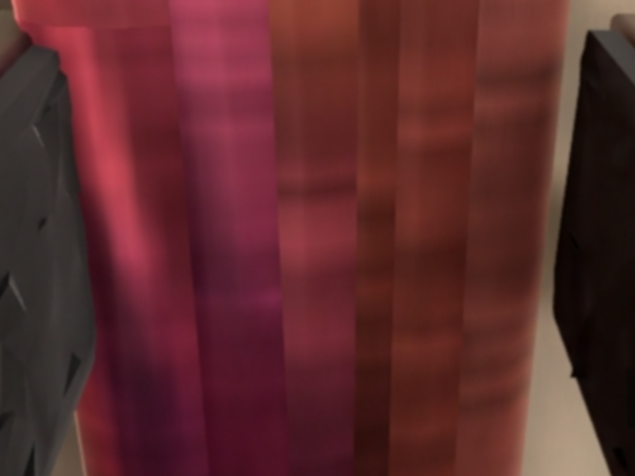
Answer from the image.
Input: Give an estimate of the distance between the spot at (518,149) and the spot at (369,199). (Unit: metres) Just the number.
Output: 0.012
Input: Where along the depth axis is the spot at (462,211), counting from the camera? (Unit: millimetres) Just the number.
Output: 73
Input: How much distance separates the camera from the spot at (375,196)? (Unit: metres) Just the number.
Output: 0.071
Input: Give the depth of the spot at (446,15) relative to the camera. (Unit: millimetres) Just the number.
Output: 67
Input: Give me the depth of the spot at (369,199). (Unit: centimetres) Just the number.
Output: 7.1
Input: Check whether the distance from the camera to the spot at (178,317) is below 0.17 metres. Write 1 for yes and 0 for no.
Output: 1
